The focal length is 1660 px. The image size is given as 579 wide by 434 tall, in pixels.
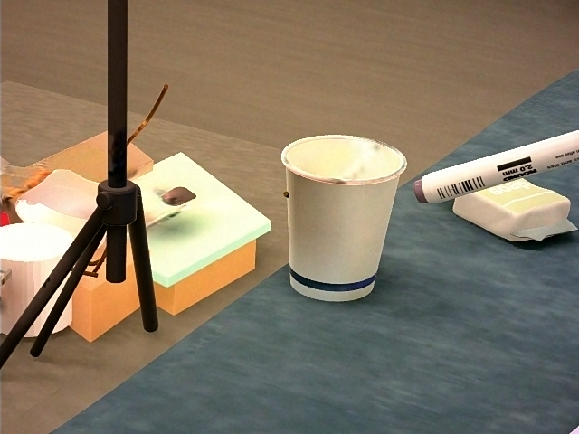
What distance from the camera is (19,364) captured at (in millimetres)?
2442

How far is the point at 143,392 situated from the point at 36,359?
1.59m

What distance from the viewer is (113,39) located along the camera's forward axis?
2089 millimetres

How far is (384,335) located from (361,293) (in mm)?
50

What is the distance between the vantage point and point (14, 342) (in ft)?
7.68

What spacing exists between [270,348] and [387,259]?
14.8 cm

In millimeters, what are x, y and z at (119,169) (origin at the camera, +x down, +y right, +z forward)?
(-62, -221, 2161)

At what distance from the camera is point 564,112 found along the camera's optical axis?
4.434ft

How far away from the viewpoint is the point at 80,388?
2388 millimetres

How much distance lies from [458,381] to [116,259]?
1322 mm

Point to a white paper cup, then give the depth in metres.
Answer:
(325, 172), 1.044 metres

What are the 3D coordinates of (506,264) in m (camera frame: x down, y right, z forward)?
(0.031, 0.140, 1.075)

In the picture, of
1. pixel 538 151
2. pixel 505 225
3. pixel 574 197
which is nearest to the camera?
pixel 538 151

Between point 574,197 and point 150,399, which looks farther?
point 574,197

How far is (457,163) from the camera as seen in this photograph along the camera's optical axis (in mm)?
1236

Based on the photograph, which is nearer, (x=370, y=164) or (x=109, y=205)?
(x=370, y=164)

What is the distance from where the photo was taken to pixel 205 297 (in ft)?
8.78

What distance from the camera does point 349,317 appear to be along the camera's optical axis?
3.263 ft
